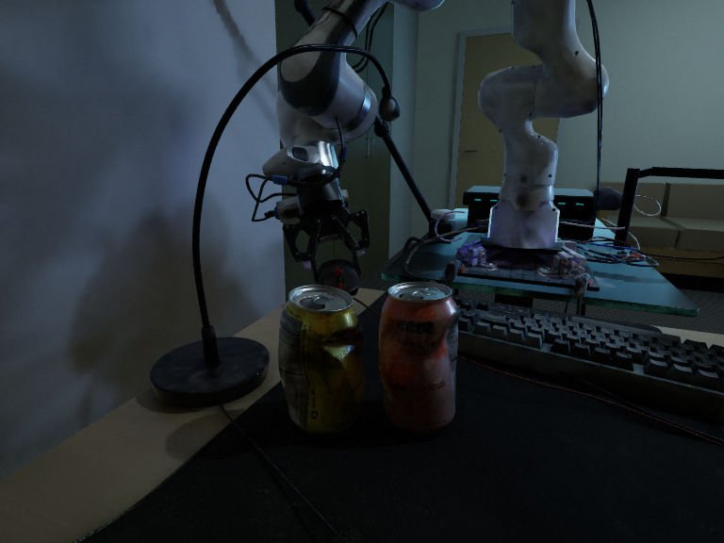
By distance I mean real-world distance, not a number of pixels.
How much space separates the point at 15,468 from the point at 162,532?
0.544 metres

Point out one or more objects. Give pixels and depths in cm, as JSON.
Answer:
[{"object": "yellow-green soda can", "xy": [324, 404], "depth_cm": 32.5}, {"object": "pink soda can", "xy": [414, 307], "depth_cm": 31.5}, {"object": "black desk lamp", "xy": [190, 383], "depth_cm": 38.6}]

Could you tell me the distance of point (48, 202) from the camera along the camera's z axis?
602 millimetres

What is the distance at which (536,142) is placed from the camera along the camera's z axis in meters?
0.839

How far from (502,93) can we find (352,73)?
0.413 m

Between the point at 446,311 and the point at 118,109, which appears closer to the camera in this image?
the point at 446,311

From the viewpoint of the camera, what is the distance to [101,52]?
652 millimetres

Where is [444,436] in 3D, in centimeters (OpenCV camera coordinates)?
(7.1, 14.2, 33.8)

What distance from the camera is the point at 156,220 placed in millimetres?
787

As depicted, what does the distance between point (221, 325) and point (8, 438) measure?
0.460 meters

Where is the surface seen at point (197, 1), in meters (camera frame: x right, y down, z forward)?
(-0.344, -0.564, 0.825)

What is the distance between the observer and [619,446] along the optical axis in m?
0.328

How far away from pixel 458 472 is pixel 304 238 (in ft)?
6.492

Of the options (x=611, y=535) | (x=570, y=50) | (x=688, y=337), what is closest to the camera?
(x=611, y=535)

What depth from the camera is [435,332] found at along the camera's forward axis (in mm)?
314

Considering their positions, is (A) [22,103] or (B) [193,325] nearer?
(A) [22,103]

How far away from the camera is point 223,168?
37.35 inches

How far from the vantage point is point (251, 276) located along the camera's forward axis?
3.586 feet
